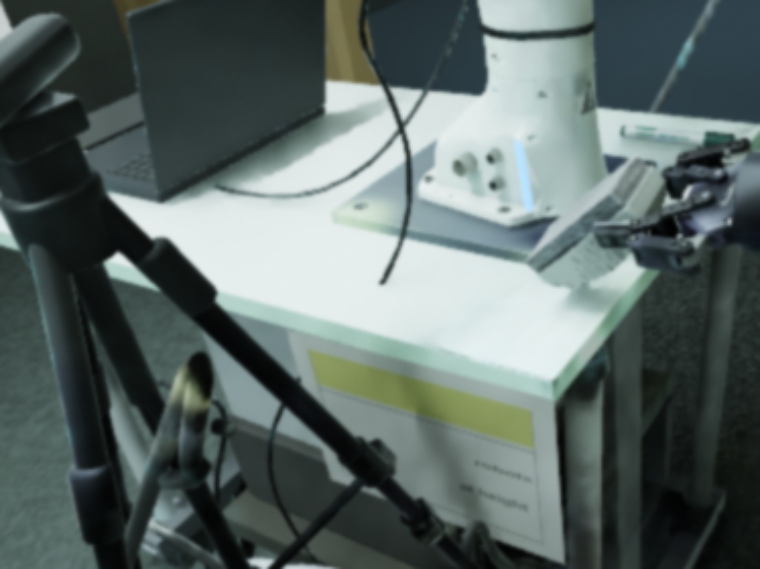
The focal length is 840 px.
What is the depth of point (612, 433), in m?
1.074
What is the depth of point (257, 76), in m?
1.125
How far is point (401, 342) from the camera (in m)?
0.782
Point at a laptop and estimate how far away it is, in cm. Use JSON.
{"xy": [230, 104], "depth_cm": 110.8}
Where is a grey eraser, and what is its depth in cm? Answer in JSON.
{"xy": [622, 200], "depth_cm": 65.9}
